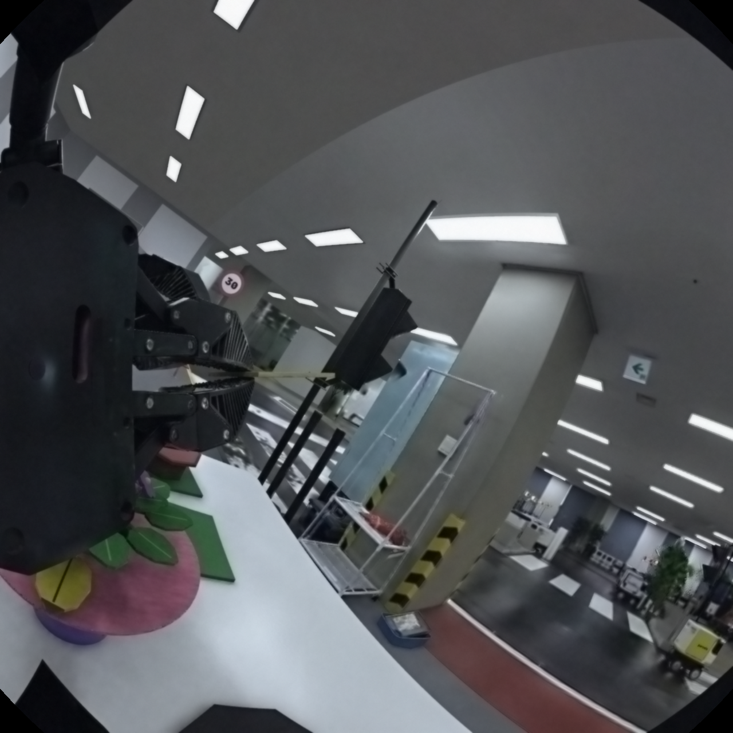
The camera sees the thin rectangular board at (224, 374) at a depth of 19.0cm.
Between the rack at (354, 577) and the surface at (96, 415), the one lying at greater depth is the rack at (354, 577).
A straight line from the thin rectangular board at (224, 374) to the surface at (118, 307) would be 13.0cm long.
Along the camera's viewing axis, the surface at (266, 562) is 47.1cm out.
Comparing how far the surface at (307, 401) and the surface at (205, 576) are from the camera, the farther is the surface at (307, 401).
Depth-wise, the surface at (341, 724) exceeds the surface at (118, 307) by 14.3cm.
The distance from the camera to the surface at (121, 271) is 6.4cm.
